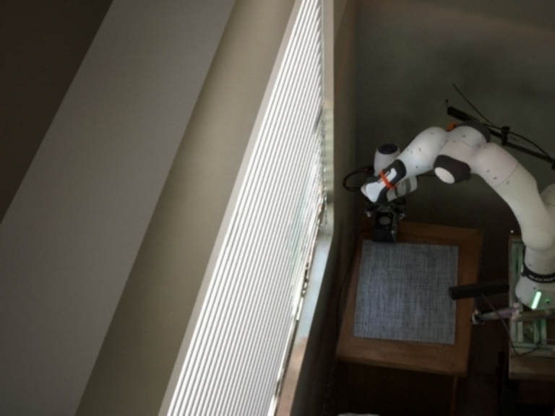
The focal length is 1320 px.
### What's the as-the-crow-flies distance from the small black box located at (381, 228) to the spot at (121, 16)?
A) 1.67 m
B) 1.13 m
A) 1.67 m

### What's the as-the-crow-flies distance from the spot at (389, 94) to the grey placemat located at (414, 304)?
A) 0.76 m
B) 0.36 m
A) 0.76 m

### What's the as-the-crow-flies distance from the spot at (276, 406) to the spot at (259, 144)?
A) 0.62 m
B) 1.04 m
C) 2.89 m
D) 1.73 m
B) 1.04 m

### What's the as-the-crow-flies distance from the spot at (498, 261) to the spot at (442, 141)?
A) 0.74 m
B) 1.21 m
C) 0.46 m
B) 1.21 m

### Need the closer of the small black box located at (381, 228) and the spot at (259, 144) to the camera.
A) the small black box located at (381, 228)
B) the spot at (259, 144)
B) the spot at (259, 144)

### How far from the camera would you say the spot at (276, 406) is?
A) 6.54 m
B) 2.27 m
C) 3.86 m
C) 3.86 m

### depth from camera for the grey placemat located at (414, 304)
A) 2.99 m
B) 4.39 m
B) 4.39 m

### Say the depth of the spot at (333, 409).
A) 1.21 m
B) 9.79 m
C) 4.88 m
D) 2.43 m
C) 4.88 m

